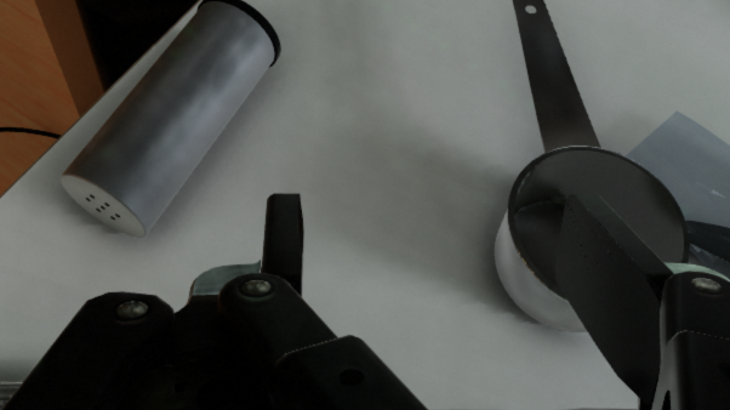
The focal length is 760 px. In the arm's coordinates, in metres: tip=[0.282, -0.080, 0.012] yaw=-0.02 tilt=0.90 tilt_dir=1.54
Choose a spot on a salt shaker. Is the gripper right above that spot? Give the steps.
Salt shaker: at (166, 149)
Spot straight below the gripper: (381, 332)
Error right in the image ≈ -0.067 m
Error up in the image ≈ 0.049 m
Image right, in the arm's axes = (cos(yaw), sin(yaw)) = (cos(-0.02), sin(-0.02)) = (1.000, -0.020)
Image up, in the arm's axes = (-sin(yaw), cos(yaw)) = (0.020, 1.000)
Move = error right × image right + error up × image up = -0.067 × (1.000, -0.020) + 0.049 × (0.020, 1.000) = (-0.066, 0.050) m
Goal = tip + move = (0.282, -0.080) + (-0.066, 0.050) = (0.216, -0.030) m
Length of the move = √((-0.066)² + 0.050²) = 0.083 m
Lined up (within 0.02 m)? 0.083 ≥ 0.02, so no
